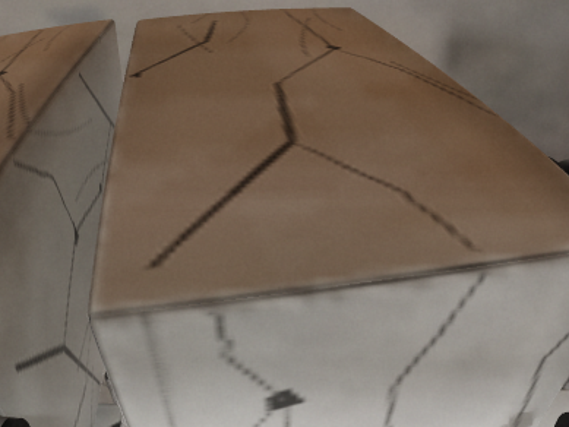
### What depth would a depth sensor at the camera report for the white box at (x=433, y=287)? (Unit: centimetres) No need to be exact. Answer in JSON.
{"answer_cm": 6}

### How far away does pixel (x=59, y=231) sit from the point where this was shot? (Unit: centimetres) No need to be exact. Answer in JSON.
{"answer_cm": 11}

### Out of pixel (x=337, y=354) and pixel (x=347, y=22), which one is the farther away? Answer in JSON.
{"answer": "pixel (x=347, y=22)"}

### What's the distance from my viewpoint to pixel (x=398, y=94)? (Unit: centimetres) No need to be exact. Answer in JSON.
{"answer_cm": 11}

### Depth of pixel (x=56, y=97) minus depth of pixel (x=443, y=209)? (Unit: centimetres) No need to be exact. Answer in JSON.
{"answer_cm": 4}

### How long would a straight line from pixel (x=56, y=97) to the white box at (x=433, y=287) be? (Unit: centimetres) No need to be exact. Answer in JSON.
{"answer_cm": 9}

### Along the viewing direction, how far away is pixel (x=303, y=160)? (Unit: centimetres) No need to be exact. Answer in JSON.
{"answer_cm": 8}

